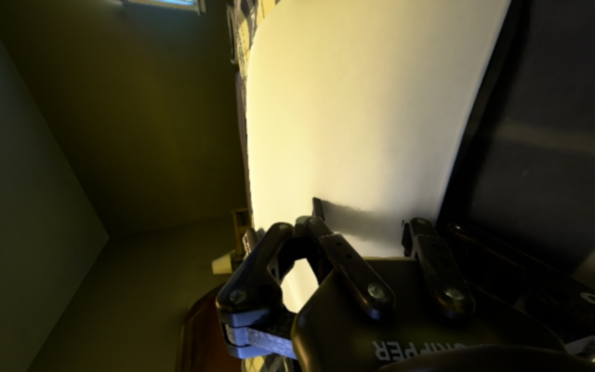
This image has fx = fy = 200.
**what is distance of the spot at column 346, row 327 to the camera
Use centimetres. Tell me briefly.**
6.3 centimetres from the camera.

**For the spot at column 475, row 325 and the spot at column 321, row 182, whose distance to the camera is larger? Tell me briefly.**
the spot at column 321, row 182

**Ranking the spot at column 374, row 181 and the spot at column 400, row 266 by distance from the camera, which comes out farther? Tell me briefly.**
I think the spot at column 374, row 181.

